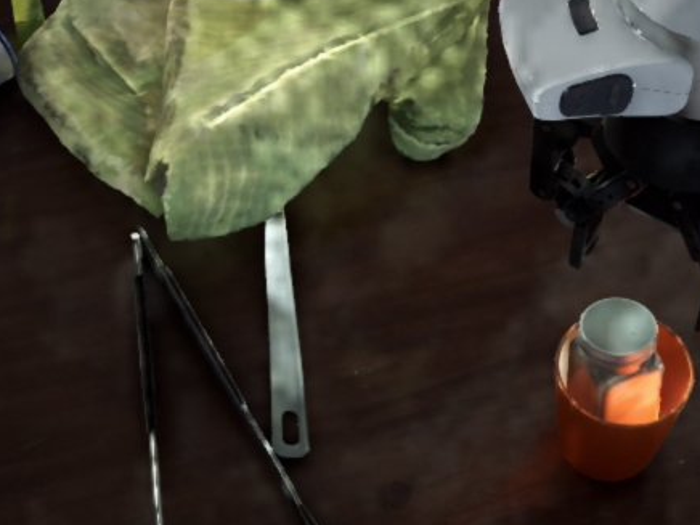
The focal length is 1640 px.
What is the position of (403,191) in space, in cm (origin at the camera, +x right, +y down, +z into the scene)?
(3.5, -4.7, 107.8)

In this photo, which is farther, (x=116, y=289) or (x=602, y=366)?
(x=116, y=289)

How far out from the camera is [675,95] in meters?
0.68

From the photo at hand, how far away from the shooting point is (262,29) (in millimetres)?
1087

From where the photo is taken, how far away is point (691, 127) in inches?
27.70

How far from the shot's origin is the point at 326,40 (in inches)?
42.07

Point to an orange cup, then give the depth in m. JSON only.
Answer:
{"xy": [586, 451], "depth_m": 0.919}

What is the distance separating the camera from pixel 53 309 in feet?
3.36

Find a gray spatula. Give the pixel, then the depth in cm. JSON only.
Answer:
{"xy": [281, 333], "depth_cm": 100.8}

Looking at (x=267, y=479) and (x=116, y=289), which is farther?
(x=116, y=289)

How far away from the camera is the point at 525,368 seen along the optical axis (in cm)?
99.8

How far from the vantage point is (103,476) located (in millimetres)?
956

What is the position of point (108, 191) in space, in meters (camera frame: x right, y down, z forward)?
(-0.158, -0.046, 1.079)

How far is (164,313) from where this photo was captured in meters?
1.02

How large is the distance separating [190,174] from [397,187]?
155 millimetres

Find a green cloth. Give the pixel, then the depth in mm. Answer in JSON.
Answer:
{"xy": [222, 98], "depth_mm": 1023}

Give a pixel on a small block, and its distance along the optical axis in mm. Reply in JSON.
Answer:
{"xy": [24, 16], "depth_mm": 1126}

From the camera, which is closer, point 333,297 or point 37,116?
point 333,297

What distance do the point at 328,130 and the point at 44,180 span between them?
0.20 meters

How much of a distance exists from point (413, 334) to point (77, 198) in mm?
242

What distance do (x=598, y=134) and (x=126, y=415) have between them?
0.36 meters
